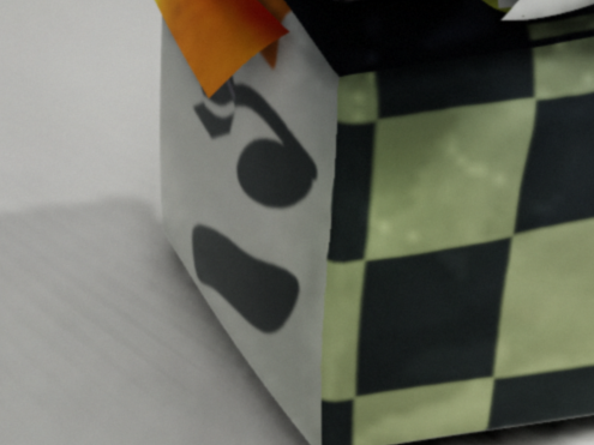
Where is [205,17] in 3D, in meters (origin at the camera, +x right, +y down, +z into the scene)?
(-0.014, -0.032, 0.422)

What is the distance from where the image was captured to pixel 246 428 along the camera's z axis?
448 millimetres

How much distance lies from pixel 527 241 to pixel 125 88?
5.48 inches

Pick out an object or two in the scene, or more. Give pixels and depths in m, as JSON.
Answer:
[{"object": "patterned block", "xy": [455, 161], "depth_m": 0.412}]

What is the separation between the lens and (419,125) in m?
0.407

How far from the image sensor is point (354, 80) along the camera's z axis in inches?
15.72

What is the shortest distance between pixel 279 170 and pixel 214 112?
2.6 cm

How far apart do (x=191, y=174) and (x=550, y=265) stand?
0.068 metres

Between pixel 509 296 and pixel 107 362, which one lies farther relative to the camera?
pixel 107 362

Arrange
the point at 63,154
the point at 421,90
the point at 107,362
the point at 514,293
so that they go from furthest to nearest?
the point at 63,154 → the point at 107,362 → the point at 514,293 → the point at 421,90

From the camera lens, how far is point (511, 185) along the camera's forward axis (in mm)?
419

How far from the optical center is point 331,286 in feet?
1.372

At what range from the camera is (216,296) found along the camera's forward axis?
0.463 metres

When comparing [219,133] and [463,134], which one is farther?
[219,133]

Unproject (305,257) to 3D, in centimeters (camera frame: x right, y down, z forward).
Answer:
(0.1, 0.5, 42.0)

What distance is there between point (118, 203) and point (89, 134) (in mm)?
26

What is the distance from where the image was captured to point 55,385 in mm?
455

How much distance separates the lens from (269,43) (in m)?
0.408
